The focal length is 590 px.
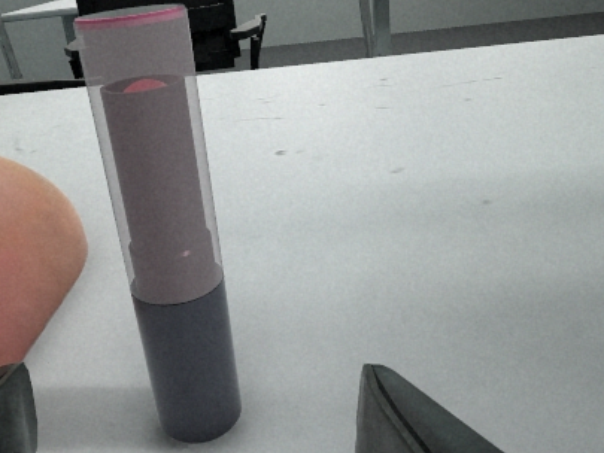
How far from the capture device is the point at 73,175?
0.938 feet

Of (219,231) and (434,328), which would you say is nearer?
(434,328)

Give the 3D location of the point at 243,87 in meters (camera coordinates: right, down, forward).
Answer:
(-0.044, -0.105, 0.435)

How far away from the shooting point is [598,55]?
0.427 meters

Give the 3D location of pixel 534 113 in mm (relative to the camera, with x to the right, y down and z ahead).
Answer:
(120, -59, 318)

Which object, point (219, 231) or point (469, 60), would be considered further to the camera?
point (469, 60)

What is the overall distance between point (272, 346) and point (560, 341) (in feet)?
0.230

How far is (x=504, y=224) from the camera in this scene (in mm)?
208

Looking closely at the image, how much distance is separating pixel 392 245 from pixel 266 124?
16.4 cm

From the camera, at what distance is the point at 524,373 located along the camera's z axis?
142 mm

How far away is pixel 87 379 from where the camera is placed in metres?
0.146

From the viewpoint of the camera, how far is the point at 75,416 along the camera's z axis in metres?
0.134

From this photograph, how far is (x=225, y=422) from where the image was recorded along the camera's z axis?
12.6cm

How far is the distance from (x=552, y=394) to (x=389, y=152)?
0.163m

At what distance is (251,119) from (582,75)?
0.209m

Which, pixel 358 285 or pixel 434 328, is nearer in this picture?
pixel 434 328

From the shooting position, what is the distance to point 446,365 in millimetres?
145
